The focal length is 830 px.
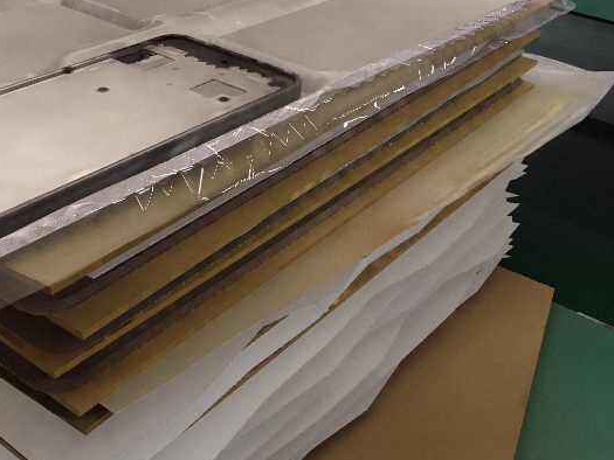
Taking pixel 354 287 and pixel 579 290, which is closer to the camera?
pixel 354 287

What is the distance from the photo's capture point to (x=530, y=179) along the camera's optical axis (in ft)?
2.465

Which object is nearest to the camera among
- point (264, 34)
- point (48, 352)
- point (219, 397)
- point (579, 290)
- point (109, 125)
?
point (48, 352)

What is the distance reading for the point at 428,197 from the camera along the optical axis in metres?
0.411

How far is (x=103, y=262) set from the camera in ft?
0.756

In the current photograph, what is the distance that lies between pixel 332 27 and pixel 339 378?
0.181 metres

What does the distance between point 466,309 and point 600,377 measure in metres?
0.095

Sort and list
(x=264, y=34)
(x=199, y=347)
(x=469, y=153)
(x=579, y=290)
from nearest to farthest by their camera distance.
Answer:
(x=199, y=347) → (x=264, y=34) → (x=469, y=153) → (x=579, y=290)

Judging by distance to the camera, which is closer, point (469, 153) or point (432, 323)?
point (469, 153)

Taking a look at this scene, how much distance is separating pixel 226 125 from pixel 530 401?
0.305 metres

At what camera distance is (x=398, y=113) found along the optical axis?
394 mm

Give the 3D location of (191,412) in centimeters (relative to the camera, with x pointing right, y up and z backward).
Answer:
(-4.5, -7.1, -32.2)

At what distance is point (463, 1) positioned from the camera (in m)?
0.441

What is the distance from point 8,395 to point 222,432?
0.286 ft

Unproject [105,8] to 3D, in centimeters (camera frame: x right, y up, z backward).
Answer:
(-9.7, 10.6, -39.7)

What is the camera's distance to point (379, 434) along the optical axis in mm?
465

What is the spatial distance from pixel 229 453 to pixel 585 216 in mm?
441

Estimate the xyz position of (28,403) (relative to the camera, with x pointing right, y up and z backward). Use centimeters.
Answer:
(-10.0, -6.2, -29.7)

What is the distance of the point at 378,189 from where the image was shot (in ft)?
1.308

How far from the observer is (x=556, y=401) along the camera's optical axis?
50.9cm

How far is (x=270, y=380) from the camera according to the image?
36.6 cm

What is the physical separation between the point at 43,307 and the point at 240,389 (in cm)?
12.5

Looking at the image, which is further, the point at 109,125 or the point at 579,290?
the point at 579,290
